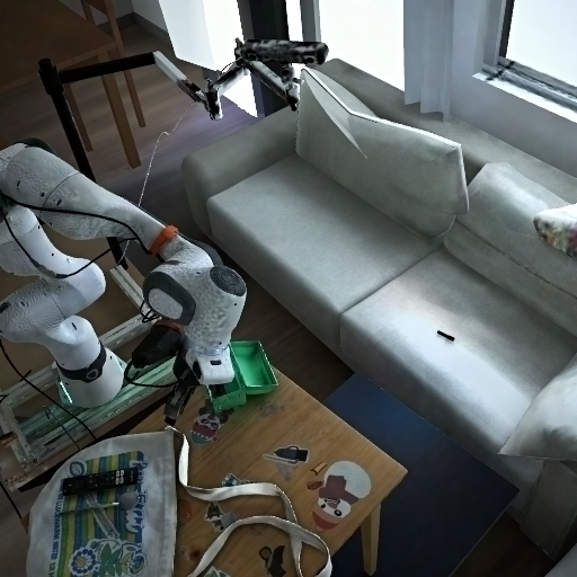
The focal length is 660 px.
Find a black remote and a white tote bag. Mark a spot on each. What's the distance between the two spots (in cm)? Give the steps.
Black remote: at (120, 476), depth ≈ 133.3 cm
White tote bag: at (107, 551), depth ≈ 124.6 cm
Offset in the image plane ≈ 11.8 cm
Depth offset = 133.3 - 124.6 = 8.7 cm
Total distance = √(offset in the image plane² + depth offset²) = √(11.8² + 8.7²) = 14.7 cm
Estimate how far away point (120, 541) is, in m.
1.258
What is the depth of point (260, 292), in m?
3.012
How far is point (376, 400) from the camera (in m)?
2.048
